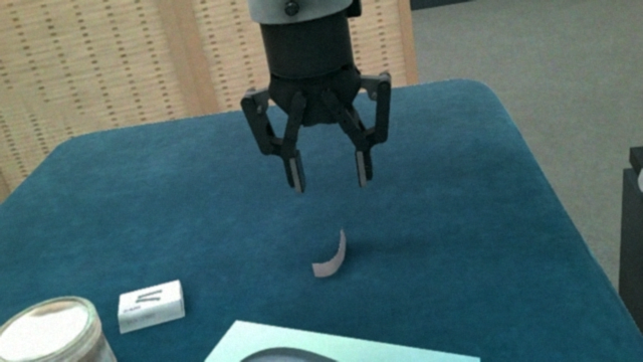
Of the surface at (x=116, y=52) and the small white box seen at (x=162, y=308), which lies nearer to the camera? Reply in plain English.

Measured from the camera, the closer of the surface at (x=116, y=52) and the small white box seen at (x=162, y=308) is the small white box seen at (x=162, y=308).

Of the surface at (x=25, y=58) and the surface at (x=641, y=182), which lies nearer to the camera? Reply in plain English.

Measured from the camera, the closer of the surface at (x=25, y=58) and the surface at (x=641, y=182) is the surface at (x=641, y=182).

Of the curved thin strip seen at (x=326, y=272) and the surface at (x=17, y=21), which lies nearer to the camera? Reply in plain English.

Measured from the camera, the closer of the curved thin strip seen at (x=326, y=272) and the surface at (x=17, y=21) is the curved thin strip seen at (x=326, y=272).

Of the surface at (x=74, y=33) and the surface at (x=294, y=160), which lies nearer to the camera? Reply in plain English.

Measured from the camera, the closer of the surface at (x=74, y=33) and the surface at (x=294, y=160) is the surface at (x=294, y=160).

What's the depth of the surface at (x=22, y=23) in this frame? Reply in plain English.

The surface at (x=22, y=23) sits 4.3 ft from the camera.

Find the distance between the surface at (x=116, y=52) and the curved thin strip seen at (x=326, y=272). Reply in plain English.

The surface at (x=116, y=52) and the curved thin strip seen at (x=326, y=272) are 3.1 ft apart.

